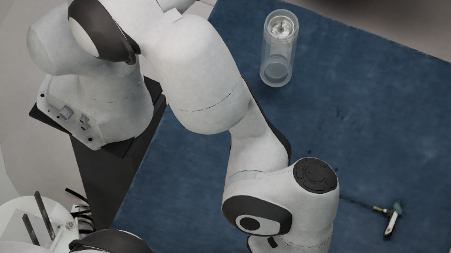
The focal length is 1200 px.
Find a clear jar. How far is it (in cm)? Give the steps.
Pixel: (271, 69)
Edge pixels: (261, 46), (295, 50)
Apparent size = √((295 - 261)² + (50 - 46)²) = 34 px
Physical size ≈ 6.2 cm
Distance = focal length × physical size / apparent size = 1200 × 6.2 / 34 = 218.8 cm
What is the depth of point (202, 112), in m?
1.67
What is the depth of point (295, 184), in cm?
180.7
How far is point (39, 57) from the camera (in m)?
1.94
